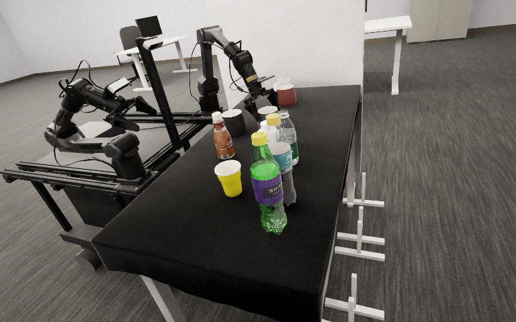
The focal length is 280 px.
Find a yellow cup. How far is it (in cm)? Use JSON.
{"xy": [227, 166], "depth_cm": 80.2}
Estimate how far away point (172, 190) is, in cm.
87.2
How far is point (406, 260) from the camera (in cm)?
137.8
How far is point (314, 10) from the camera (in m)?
1.345
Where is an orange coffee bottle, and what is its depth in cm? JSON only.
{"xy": [223, 153], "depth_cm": 96.0}
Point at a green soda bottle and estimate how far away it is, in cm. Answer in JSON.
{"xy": [266, 191], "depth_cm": 56.7}
